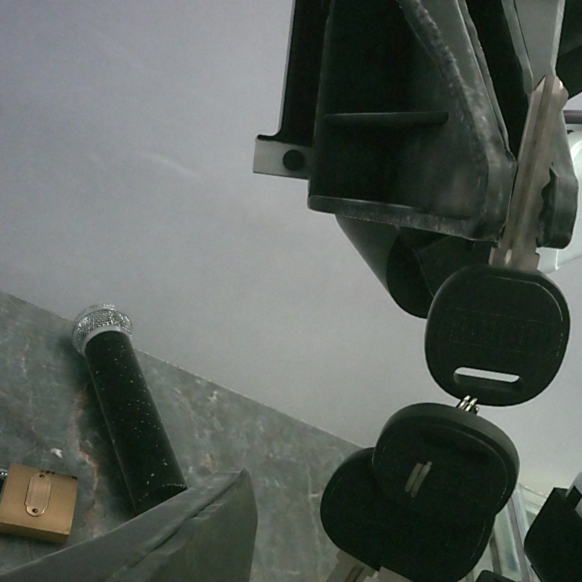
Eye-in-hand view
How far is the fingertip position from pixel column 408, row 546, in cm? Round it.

6 centimetres.

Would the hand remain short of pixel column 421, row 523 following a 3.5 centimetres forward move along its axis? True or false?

False.

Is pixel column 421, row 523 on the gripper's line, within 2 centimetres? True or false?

False.

